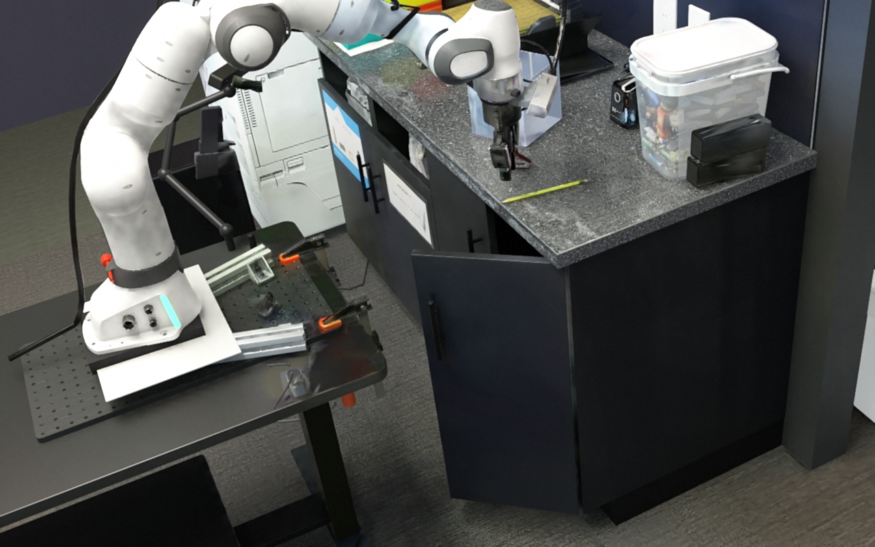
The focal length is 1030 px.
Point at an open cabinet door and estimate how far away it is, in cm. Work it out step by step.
Location: (484, 331)
Opposite edges: (432, 385), (572, 377)
Apparent size = √((572 - 432)² + (385 - 377)²) = 140 px
Physical size ≈ 31.6 cm
Depth = focal length · physical size / apparent size = 1030 · 31.6 / 140 = 232.5 cm
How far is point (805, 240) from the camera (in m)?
2.249
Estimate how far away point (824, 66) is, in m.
2.009
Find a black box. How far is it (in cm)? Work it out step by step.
Location: (705, 143)
Opposite edges: (690, 148), (771, 128)
Apparent size = √((771 - 690)² + (148 - 128)²) = 83 px
Physical size ≈ 16.0 cm
Depth = focal length · physical size / apparent size = 1030 · 16.0 / 83 = 198.6 cm
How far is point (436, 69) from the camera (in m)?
1.855
